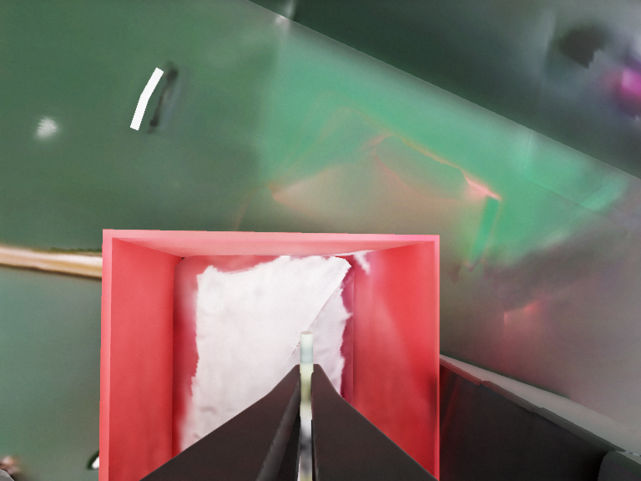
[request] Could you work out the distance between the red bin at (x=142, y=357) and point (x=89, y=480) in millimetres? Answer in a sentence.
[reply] It's about 92 mm.
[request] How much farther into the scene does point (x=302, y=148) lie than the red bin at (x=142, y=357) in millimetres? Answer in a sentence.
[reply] It's 68 mm deeper.
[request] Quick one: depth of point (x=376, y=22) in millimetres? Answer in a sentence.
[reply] Its depth is about 175 mm.
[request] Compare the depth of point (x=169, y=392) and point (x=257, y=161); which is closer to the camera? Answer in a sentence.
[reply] Point (x=169, y=392) is in front.
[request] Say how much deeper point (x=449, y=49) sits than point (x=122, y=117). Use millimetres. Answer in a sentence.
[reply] I'd say 58 mm.
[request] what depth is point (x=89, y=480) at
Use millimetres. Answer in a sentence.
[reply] The camera is 127 mm from point (x=89, y=480).
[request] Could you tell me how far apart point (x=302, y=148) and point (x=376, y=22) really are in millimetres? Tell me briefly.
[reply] Roughly 95 mm.
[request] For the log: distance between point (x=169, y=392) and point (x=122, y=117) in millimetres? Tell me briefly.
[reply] roughly 125 mm
